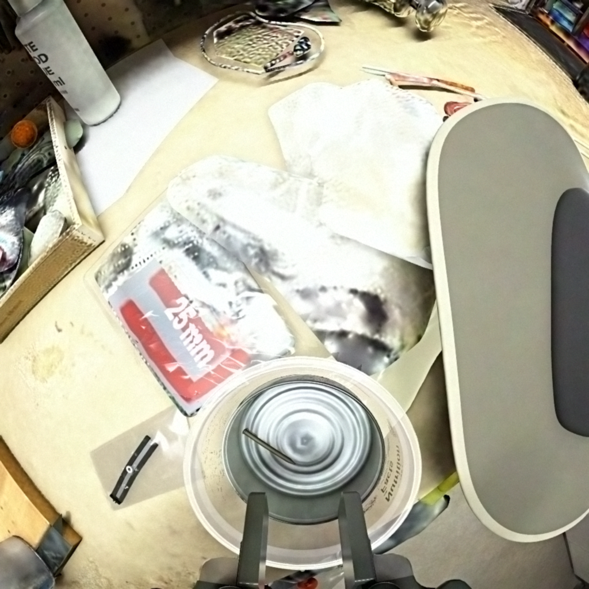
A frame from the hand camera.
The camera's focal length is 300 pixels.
Operator: how far the plastic bags at x=355, y=278 from the small plastic bag at x=134, y=456
I need it in centimetres.
Robot: 20.1 centimetres
Operator: Estimate how far the white bottle at x=77, y=58 lies from the spot at pixel x=194, y=72 in the physical scene. I need it in centimetres.
Robot: 13.2 centimetres
Operator: Quick one: depth of the spot at pixel x=480, y=470? I need it in centimetres.
Robot: 11.9 centimetres
Operator: Which is farther out, the spot at pixel x=194, y=72 or the plastic bags at x=355, y=278?
Robot: the spot at pixel x=194, y=72
